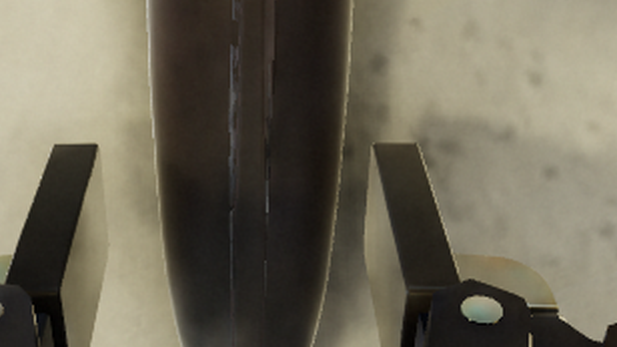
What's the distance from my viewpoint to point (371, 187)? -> 15.0 cm.
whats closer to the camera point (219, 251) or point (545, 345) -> Point (545, 345).
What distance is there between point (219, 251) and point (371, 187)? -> 2.7 cm.
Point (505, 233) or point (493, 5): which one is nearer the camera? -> Point (493, 5).
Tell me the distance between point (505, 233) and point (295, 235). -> 4.6 cm.
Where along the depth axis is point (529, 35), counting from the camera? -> 15.6 cm.
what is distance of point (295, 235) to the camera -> 15.4 cm.
